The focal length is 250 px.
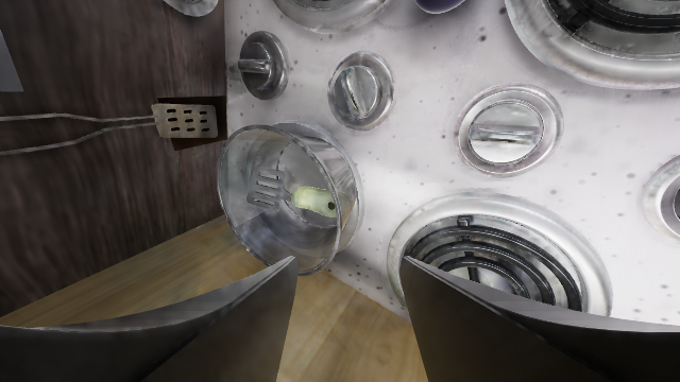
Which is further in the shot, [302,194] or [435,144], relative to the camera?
[302,194]

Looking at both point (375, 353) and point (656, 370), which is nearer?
point (656, 370)

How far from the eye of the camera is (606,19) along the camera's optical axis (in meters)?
0.100

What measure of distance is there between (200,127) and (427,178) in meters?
0.200

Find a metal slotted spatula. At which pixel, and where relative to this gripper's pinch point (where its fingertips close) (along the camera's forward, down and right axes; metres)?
(209,109), offset (0.109, -0.108, -0.122)

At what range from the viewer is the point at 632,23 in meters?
0.097

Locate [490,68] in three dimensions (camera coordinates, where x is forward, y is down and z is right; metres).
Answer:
(0.139, -0.069, 0.084)

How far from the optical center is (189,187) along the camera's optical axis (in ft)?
0.831

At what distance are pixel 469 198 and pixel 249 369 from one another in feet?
0.488

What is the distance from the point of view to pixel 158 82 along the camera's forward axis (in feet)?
0.638

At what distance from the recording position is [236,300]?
0.054 m

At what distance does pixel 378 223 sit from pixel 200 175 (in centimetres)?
19.1

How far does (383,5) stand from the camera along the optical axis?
0.149 meters

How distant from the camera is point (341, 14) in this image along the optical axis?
0.519ft

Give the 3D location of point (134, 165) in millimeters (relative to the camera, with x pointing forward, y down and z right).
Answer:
(202, -21, -168)

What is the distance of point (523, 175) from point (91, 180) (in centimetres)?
29.4

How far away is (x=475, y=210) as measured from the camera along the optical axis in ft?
0.513

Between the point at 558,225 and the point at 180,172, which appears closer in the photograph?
the point at 558,225
